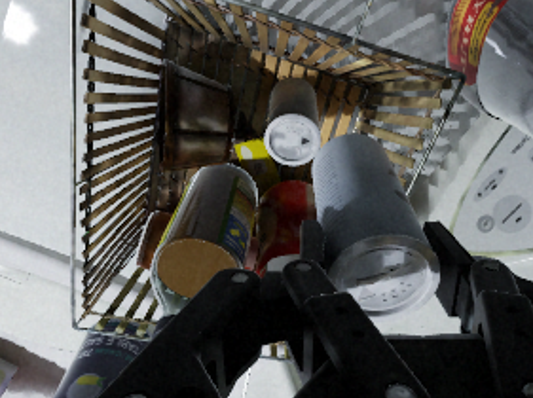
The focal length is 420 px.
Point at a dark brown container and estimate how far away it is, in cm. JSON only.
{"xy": [207, 131], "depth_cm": 32.5}
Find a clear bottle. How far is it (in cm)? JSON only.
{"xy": [503, 25], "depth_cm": 27.1}
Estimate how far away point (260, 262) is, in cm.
35.2
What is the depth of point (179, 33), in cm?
35.7
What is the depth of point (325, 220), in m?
0.169
